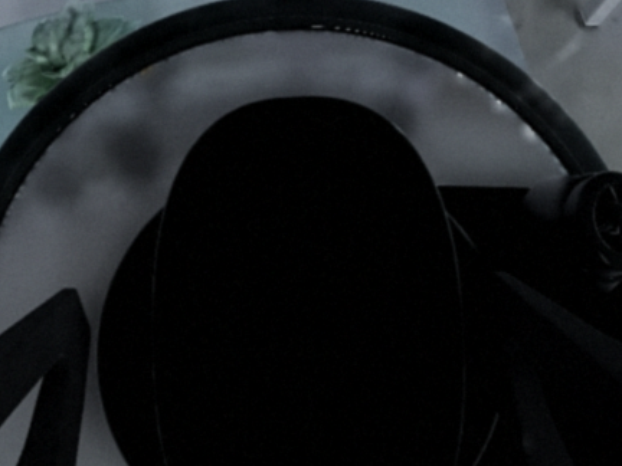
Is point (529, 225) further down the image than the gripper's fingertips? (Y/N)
N
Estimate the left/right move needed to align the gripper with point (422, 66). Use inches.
Right: 1.7 in
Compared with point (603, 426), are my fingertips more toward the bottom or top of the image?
Top
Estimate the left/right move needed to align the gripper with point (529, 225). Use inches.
Right: 2.5 in
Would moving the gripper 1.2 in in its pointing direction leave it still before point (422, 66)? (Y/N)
Y
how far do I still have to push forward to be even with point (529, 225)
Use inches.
0.9 in
